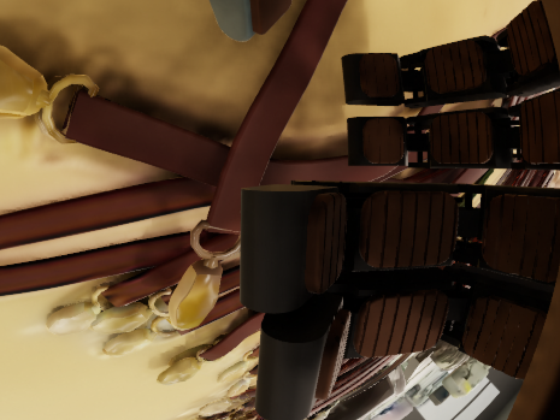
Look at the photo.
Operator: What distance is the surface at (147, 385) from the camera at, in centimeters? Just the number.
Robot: 19.9
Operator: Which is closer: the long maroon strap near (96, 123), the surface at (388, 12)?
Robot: long maroon strap near (96, 123)
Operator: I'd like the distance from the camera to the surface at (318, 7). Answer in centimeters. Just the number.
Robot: 8.9
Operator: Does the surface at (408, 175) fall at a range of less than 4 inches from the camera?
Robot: no
